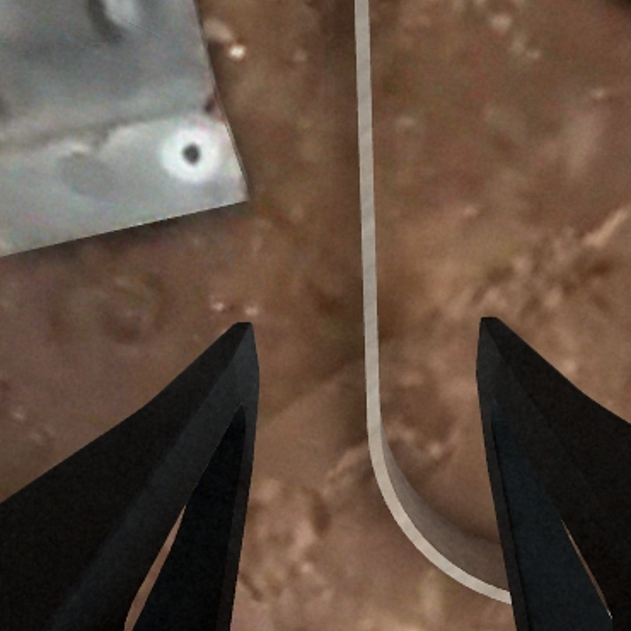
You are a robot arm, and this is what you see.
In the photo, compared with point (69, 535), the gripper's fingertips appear higher.
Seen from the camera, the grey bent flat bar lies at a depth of 0.164 m.
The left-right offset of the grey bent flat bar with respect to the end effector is 0.012 m right.
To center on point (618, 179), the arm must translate right.
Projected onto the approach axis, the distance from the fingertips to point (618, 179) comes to 0.057 m.
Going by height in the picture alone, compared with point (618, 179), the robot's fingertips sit lower.
